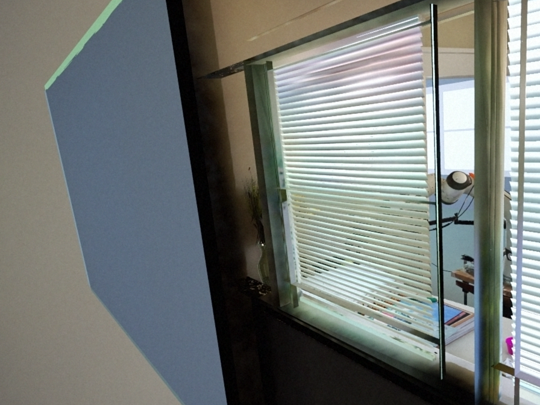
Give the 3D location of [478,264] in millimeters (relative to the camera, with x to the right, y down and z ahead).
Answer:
(429, 128, 802)

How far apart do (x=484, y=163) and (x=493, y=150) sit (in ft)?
0.10

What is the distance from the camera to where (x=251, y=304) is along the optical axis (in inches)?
73.83

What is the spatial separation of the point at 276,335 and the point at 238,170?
2.470ft

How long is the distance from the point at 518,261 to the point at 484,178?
0.577 feet

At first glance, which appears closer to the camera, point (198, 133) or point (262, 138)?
point (262, 138)

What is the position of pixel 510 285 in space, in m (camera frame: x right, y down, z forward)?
(1.237, 0.426, 1.999)

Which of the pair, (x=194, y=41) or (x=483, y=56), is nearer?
(x=483, y=56)

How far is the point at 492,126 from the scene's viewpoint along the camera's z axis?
2.492ft

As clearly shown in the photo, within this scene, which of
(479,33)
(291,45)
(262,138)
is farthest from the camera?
(262,138)

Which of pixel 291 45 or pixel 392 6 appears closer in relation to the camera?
pixel 392 6

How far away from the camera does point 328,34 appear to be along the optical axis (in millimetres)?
1050

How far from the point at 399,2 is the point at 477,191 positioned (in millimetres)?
419

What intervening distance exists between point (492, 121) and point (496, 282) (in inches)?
13.06

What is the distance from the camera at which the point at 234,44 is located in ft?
5.61

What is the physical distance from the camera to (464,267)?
7.493 ft

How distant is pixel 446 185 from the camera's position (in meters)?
2.00

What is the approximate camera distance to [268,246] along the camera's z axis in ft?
4.71

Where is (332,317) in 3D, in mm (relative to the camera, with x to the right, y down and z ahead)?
(213, 395, 1342)

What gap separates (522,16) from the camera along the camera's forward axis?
681 millimetres

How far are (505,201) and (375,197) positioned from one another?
1254mm

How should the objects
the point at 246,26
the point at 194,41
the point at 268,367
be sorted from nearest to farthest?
the point at 194,41, the point at 246,26, the point at 268,367

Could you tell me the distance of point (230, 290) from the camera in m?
1.80
